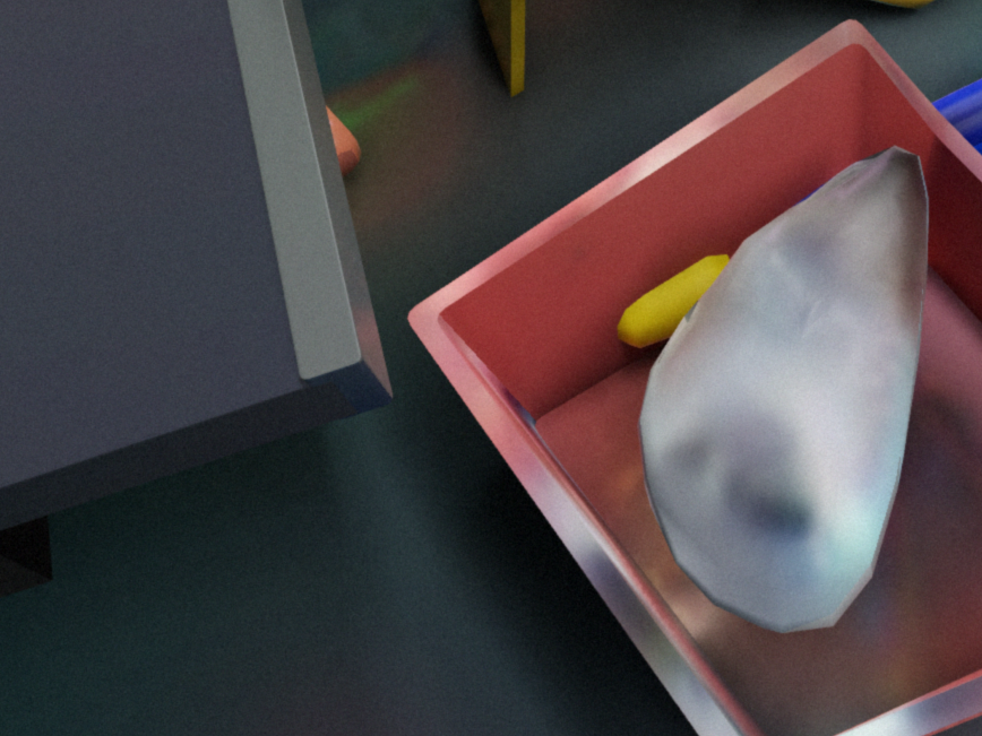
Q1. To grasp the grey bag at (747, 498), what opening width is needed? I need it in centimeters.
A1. 4.5 centimeters

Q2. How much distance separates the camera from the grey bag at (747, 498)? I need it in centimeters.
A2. 20.0 centimeters

